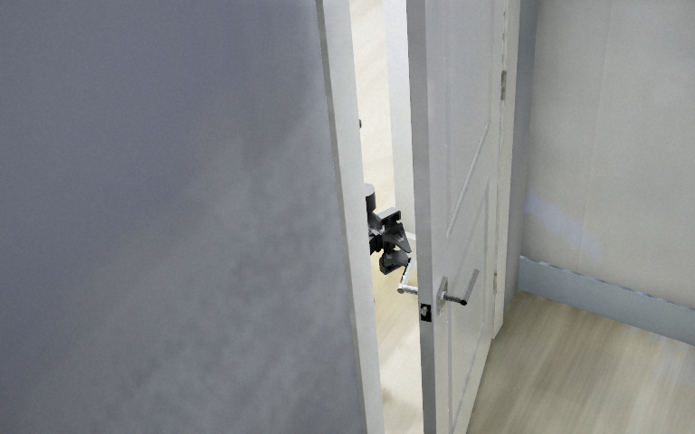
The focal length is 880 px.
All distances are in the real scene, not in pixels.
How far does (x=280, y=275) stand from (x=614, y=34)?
4.500 feet

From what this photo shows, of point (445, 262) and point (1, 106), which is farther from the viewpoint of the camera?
point (445, 262)

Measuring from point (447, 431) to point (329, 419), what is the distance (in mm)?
541

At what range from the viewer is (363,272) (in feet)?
6.24

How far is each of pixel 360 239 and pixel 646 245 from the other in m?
1.40

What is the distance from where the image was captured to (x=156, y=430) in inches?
54.61

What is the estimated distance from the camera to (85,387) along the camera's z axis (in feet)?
3.95

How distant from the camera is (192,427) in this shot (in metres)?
1.48

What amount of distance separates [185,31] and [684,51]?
1.68 meters

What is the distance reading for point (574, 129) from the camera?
2732 mm

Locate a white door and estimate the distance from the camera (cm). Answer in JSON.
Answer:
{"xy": [456, 135], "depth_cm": 191.2}

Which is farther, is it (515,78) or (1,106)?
(515,78)

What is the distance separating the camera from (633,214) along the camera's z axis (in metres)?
2.81

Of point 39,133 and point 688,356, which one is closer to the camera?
point 39,133

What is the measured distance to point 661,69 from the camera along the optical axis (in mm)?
2462

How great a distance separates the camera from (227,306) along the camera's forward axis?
1475 mm

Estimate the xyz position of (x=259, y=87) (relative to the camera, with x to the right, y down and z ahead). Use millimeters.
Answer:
(-138, -203, 1376)

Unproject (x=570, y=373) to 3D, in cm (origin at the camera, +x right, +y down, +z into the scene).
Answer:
(75.0, 52.8, 295.9)
